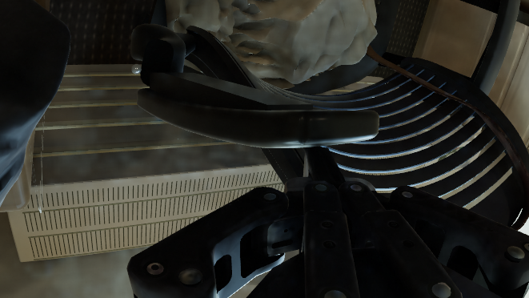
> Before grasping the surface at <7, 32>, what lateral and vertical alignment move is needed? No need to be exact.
0.20 metres left / 0.07 metres up
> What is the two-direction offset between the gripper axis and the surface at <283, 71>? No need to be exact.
0.02 metres right / 0.04 metres down
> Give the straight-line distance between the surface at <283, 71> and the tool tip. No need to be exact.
0.41 metres
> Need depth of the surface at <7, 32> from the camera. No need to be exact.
0.21 metres
